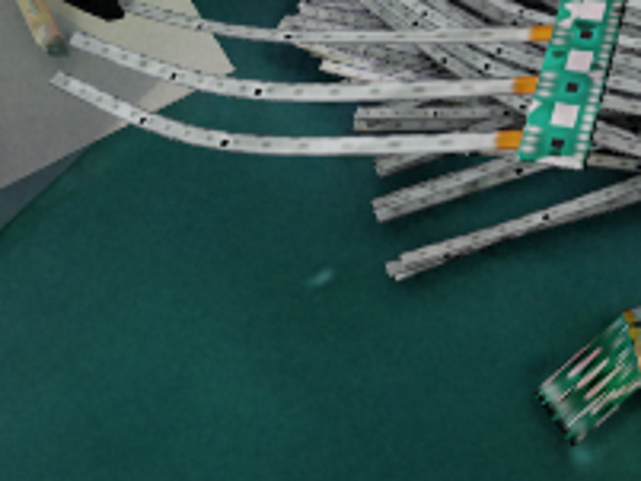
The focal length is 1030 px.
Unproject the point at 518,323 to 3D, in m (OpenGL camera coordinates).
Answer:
(0.105, -0.043, -0.550)

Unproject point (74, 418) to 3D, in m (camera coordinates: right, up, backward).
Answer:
(-0.130, -0.094, -0.555)

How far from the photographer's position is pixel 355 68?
615 millimetres

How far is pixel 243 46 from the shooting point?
0.66 meters

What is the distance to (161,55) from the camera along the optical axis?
0.66 meters

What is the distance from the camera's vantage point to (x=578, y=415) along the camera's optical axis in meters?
0.51

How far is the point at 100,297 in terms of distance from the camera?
586 millimetres

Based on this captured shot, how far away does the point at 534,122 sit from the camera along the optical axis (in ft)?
1.27

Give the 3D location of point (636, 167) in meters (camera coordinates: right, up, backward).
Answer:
(0.177, 0.041, -0.576)

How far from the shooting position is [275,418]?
54.2cm

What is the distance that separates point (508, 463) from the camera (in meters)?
0.52

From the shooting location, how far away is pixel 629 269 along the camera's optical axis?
0.56m
